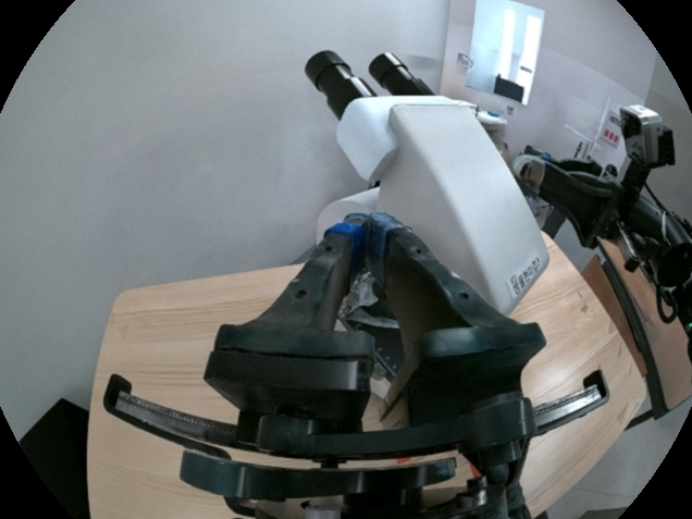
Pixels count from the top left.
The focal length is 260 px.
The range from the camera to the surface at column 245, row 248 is 111.9 centimeters.
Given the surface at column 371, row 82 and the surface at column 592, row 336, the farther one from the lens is the surface at column 371, row 82.
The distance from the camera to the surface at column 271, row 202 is 112.2 centimeters.
